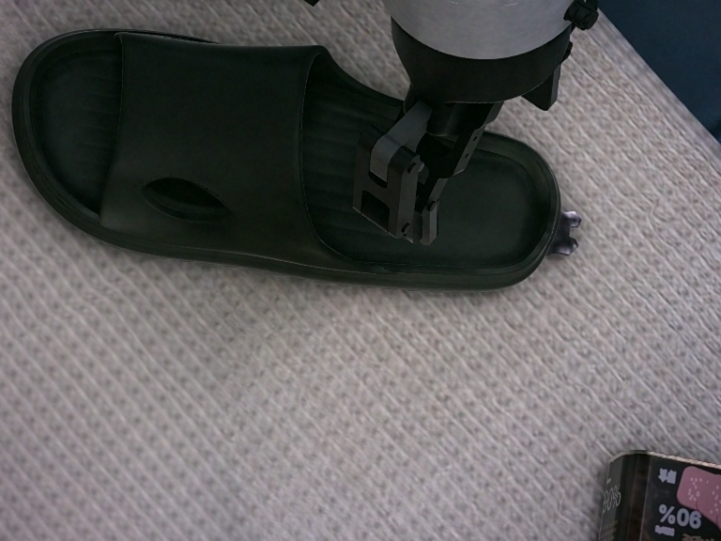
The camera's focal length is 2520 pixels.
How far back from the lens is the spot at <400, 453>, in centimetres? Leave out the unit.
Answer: 126
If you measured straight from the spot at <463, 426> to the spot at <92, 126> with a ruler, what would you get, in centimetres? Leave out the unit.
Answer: 24
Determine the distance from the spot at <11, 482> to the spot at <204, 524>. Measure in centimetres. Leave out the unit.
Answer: 10
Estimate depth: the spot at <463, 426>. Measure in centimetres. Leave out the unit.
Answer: 127
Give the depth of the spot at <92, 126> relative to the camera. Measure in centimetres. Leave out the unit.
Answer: 126
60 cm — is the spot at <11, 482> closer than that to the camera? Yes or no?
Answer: No.
